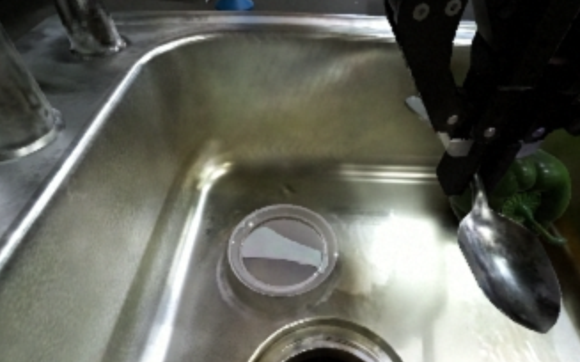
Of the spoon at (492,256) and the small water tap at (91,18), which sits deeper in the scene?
The small water tap

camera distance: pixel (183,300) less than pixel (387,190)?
Yes

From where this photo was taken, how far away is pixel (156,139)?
0.258 metres

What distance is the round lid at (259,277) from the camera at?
0.260 metres

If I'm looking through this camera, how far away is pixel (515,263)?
0.147 metres

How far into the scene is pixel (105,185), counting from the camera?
0.195 metres

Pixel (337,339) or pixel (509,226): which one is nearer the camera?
Pixel (509,226)

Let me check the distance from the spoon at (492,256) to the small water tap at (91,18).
0.273 metres

